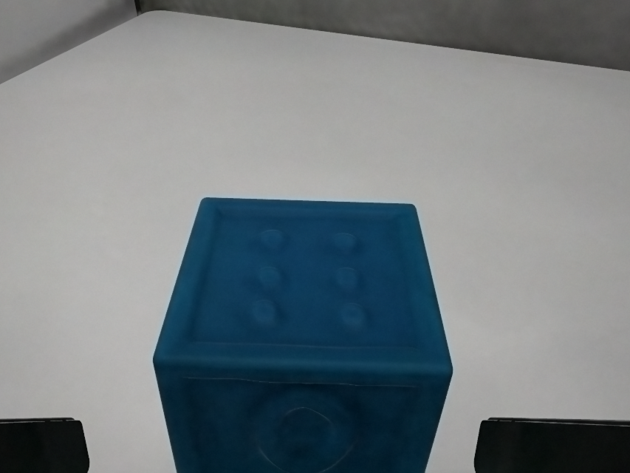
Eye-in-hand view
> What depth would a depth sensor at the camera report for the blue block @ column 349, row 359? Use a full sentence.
The range from the camera to the blue block @ column 349, row 359 is 0.102 m.
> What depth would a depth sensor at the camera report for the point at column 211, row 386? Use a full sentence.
The range from the camera to the point at column 211, row 386 is 0.107 m.
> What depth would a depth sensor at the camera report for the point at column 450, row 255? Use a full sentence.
The range from the camera to the point at column 450, row 255 is 0.471 m.
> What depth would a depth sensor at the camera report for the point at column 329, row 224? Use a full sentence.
The range from the camera to the point at column 329, row 224 is 0.137 m.
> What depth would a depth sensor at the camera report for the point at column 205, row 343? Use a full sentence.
The range from the camera to the point at column 205, row 343 is 0.105 m.
